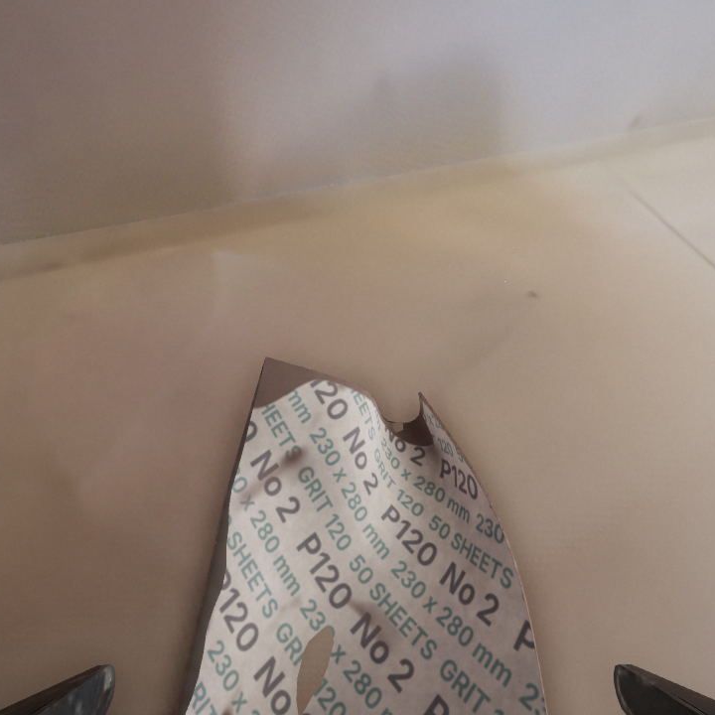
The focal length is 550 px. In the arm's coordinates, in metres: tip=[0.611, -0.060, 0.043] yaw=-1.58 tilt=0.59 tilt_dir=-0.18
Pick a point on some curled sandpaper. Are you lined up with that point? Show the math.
Curled sandpaper: pixel (300, 479)
Going straight down, the gripper lands at: (344, 676)
Gap right in the picture ≈ -0.016 m
Gap up in the picture ≈ 0.051 m
Picture right, in the arm's axes = (cos(yaw), sin(yaw)) = (cos(-1.58), sin(-1.58)) = (-0.009, -1.000)
Picture up, in the arm's axes = (-sin(yaw), cos(yaw)) = (1.000, -0.009)
Move = gap right * picture right + gap up * picture up = -0.016 * (-0.009, -1.000) + 0.051 * (1.000, -0.009) = (0.051, 0.016) m
New position = tip + move = (0.611, -0.060) + (0.051, 0.016) = (0.662, -0.044) m
Distance to move = sqrt(0.051^2 + 0.016^2) = 0.053 m
Lined up (within 0.02 m)? 0.053 >= 0.02, so no
